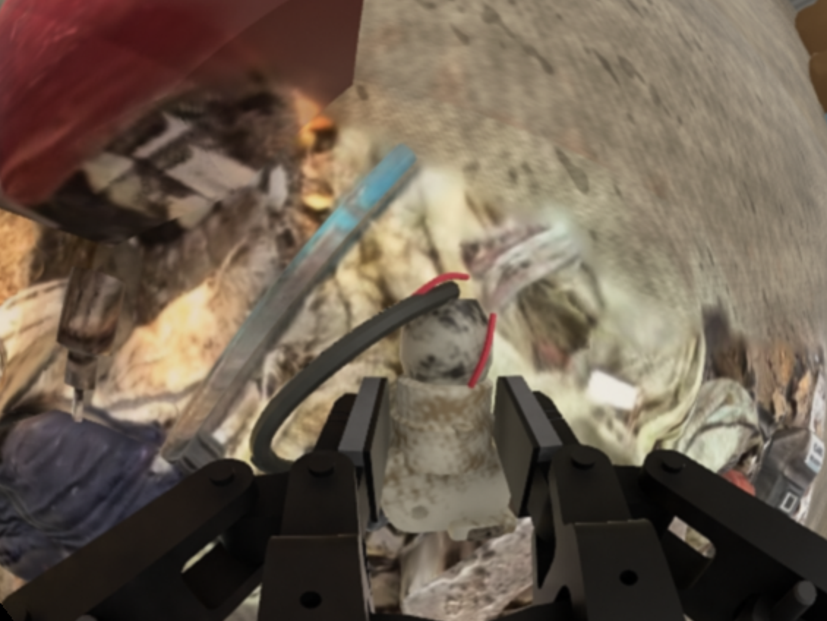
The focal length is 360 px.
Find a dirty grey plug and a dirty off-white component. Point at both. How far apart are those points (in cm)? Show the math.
Dirty grey plug: pixel (458, 347), depth ≈ 9.2 cm
Dirty off-white component: pixel (451, 465), depth ≈ 9.0 cm
Offset in the image plane ≈ 3.2 cm
Depth offset = 9.2 - 9.0 = 0.2 cm
Total distance = √(offset in the image plane² + depth offset²) = √(3.2² + 0.2²) = 3.2 cm
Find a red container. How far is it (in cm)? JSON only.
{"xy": [229, 72], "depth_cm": 10.7}
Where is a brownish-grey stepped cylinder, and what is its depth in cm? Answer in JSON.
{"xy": [87, 295], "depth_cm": 15.0}
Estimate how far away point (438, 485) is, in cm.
9.5
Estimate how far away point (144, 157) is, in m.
0.11
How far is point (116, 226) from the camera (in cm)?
15.2
